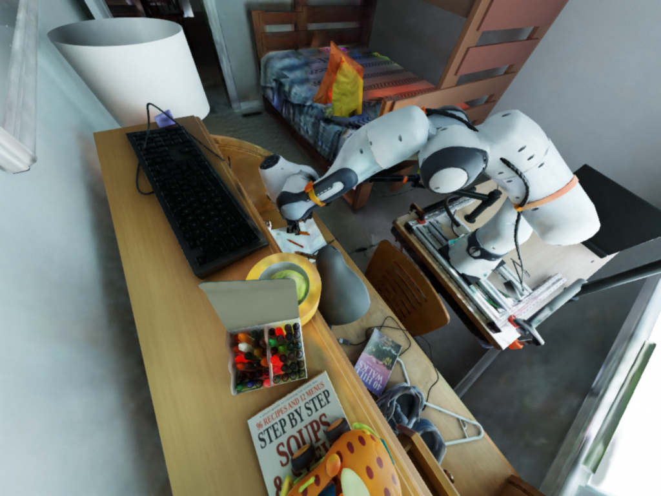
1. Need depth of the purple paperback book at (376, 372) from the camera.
~648 millimeters.
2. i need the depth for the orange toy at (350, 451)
~203 millimeters.
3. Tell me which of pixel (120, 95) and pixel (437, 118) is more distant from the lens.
Pixel (120, 95).
